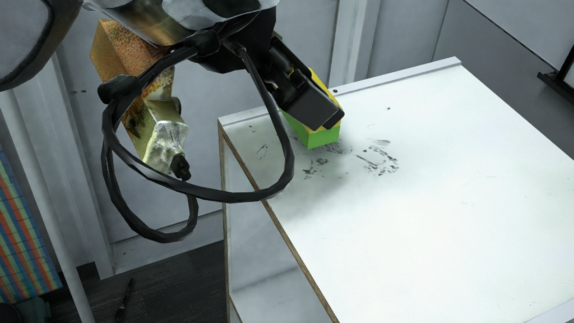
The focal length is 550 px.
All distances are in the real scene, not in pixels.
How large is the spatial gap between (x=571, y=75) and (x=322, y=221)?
1.227m

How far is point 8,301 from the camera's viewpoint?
1764mm

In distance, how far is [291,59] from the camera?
1.403ft

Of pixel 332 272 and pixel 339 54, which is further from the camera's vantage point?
pixel 339 54

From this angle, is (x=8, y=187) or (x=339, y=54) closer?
(x=8, y=187)

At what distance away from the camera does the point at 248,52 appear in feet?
1.266

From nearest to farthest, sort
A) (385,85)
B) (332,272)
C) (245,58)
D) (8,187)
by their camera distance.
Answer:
(245,58) → (332,272) → (385,85) → (8,187)

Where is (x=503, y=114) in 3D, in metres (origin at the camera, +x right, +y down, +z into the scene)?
(0.227, -0.049, 0.579)

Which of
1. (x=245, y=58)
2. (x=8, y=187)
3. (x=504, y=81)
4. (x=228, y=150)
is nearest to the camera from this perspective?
(x=245, y=58)

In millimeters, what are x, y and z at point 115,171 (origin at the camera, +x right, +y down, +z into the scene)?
(-584, 35, 1882)

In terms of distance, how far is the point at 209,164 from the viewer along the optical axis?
2.056 m

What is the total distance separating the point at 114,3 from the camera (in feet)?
1.054

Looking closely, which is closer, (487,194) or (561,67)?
(487,194)

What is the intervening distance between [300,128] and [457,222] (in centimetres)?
15.9

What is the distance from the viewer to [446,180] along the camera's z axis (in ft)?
1.655

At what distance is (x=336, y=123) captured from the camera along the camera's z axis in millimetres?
496

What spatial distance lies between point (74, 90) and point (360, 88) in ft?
4.062

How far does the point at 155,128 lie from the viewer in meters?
0.344

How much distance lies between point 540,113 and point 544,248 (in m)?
1.279

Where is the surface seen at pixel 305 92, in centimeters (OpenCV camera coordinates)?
(1.3, -4.9, 39.2)

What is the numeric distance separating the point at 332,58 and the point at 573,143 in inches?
32.53

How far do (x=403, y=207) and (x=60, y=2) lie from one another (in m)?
0.314

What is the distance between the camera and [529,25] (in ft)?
5.090
